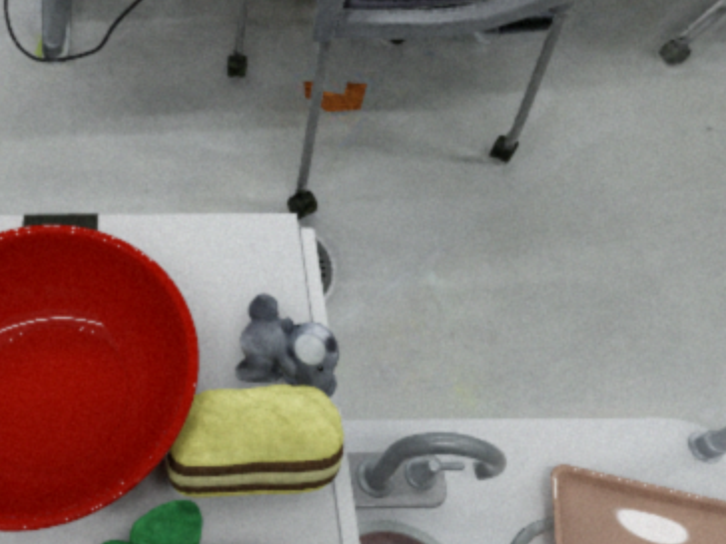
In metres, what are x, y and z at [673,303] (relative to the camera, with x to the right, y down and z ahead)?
(0.572, 0.065, 1.556)

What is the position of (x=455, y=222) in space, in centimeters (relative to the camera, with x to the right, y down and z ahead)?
(16.1, -10.9, 154.3)

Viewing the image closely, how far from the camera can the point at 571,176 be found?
5.548 feet

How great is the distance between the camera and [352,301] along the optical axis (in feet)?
4.50

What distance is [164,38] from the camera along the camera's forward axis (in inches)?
65.18

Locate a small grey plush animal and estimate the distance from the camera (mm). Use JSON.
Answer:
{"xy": [302, 347], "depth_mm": 339}

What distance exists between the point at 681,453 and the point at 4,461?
754 millimetres

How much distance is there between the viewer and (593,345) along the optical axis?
1455 millimetres

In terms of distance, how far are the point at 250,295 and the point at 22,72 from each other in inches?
57.15

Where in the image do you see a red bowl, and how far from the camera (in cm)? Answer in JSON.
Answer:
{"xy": [64, 387], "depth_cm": 32.9}

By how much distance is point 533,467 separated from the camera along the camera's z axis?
31.24 inches

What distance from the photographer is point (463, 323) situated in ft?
4.62

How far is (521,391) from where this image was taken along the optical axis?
1360mm

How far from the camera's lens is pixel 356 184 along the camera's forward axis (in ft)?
5.04

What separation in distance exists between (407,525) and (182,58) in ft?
4.36
